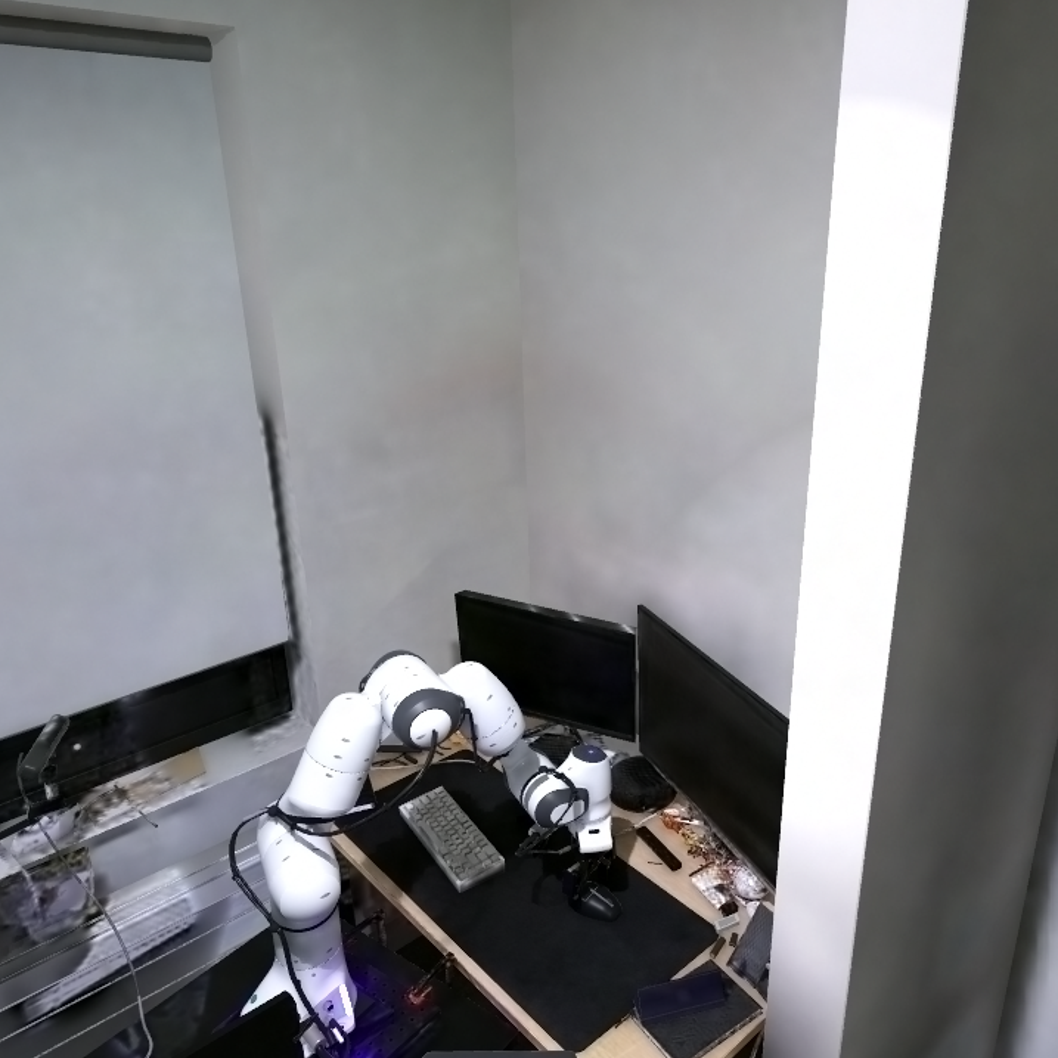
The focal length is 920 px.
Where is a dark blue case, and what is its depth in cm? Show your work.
Position in the image: (701, 989)
Opposite edges: (636, 1008), (722, 986)
Size in the image = √((722 - 636)² + (1008 - 986)²) = 89 px
Actual size ≈ 16.3 cm
Distance = focal length · actual size / size in the image = 920 · 16.3 / 89 = 168.5 cm
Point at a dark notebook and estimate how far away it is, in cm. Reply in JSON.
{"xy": [670, 1036], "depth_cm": 162.5}
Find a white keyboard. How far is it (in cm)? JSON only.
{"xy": [478, 856], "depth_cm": 201.9}
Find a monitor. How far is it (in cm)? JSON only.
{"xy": [585, 651], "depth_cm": 224.5}
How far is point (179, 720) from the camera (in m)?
2.370
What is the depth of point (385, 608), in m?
2.480
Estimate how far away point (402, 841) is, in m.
2.105
